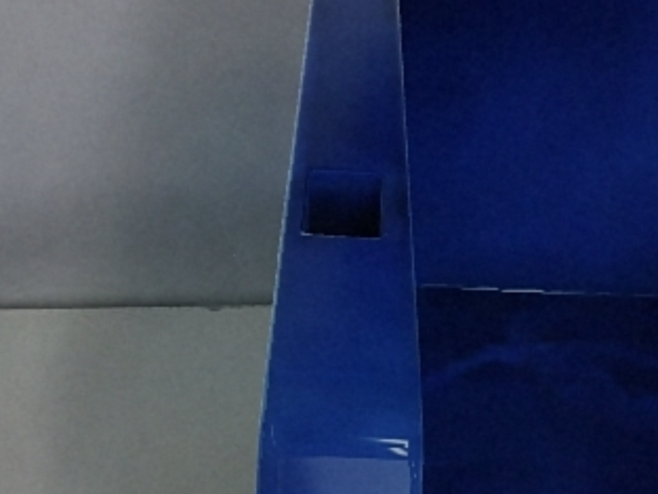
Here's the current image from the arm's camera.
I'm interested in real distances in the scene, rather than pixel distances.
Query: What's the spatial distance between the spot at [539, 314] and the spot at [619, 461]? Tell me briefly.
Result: Roughly 54 millimetres.
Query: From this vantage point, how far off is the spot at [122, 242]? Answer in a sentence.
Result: The spot at [122, 242] sits about 477 millimetres away.
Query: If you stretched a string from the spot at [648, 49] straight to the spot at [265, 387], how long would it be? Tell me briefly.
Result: Looks like 204 millimetres.
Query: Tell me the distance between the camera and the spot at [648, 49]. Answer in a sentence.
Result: That's 269 millimetres.
